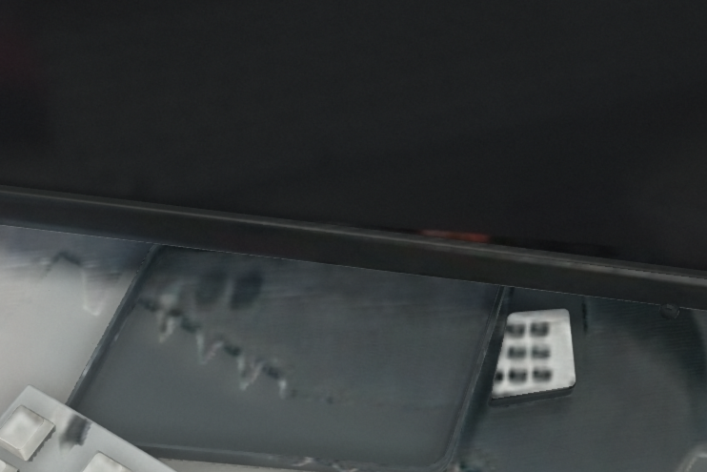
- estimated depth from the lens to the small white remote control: 537 millimeters
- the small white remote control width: 34 millimeters
